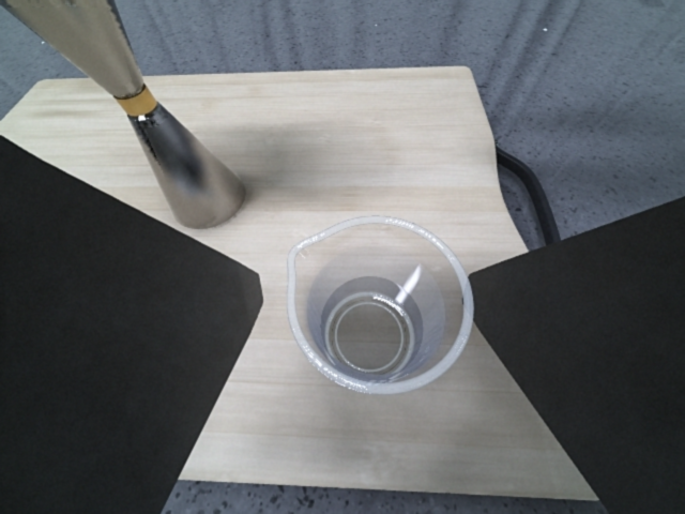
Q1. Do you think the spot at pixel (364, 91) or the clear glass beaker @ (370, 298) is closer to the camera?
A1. the clear glass beaker @ (370, 298)

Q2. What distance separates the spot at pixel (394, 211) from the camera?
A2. 6.1 in

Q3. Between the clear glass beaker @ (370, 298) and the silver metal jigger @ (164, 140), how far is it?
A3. 4.5 in

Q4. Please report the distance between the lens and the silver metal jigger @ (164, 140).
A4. 4.7 in

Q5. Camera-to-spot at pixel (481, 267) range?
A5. 5.4 in

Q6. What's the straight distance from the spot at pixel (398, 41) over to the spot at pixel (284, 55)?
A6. 4.7 in

